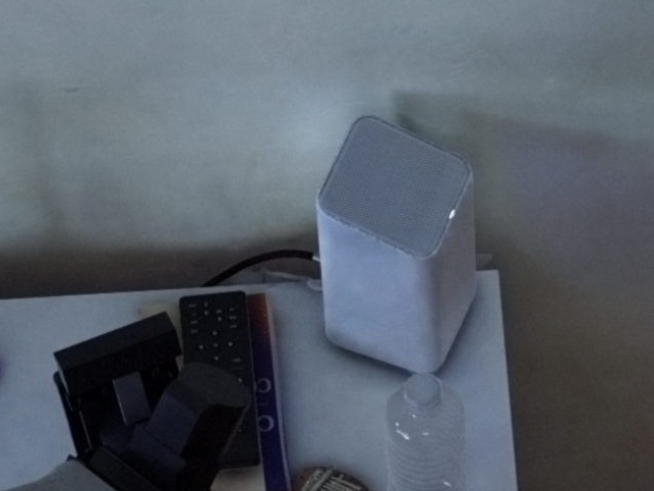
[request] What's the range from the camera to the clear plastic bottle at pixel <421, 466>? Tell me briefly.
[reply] The camera is 4.00 m from the clear plastic bottle at pixel <421, 466>.
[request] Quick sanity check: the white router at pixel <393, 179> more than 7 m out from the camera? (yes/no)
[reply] no
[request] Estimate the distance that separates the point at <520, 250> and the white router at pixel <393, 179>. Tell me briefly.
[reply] I'd say 0.27 m.
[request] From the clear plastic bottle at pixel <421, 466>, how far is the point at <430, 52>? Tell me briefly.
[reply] About 0.33 m.
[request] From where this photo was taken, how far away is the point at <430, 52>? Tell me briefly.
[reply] About 4.04 m from the camera.
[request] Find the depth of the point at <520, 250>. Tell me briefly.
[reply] Maybe 4.29 m.
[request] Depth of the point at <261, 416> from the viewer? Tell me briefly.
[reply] Somewhere near 4.14 m.
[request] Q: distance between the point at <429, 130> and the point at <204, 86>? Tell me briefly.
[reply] That's roughly 0.19 m.
